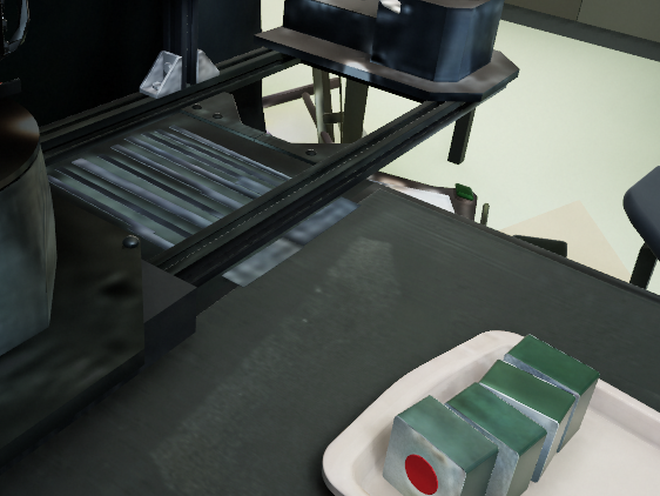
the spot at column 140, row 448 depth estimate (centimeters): 34.3
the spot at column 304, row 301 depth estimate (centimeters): 44.6
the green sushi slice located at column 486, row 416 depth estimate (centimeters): 32.8
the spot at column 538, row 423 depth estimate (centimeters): 32.9
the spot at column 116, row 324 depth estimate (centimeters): 33.9
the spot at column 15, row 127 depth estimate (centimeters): 31.9
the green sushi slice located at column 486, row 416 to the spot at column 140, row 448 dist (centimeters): 14.8
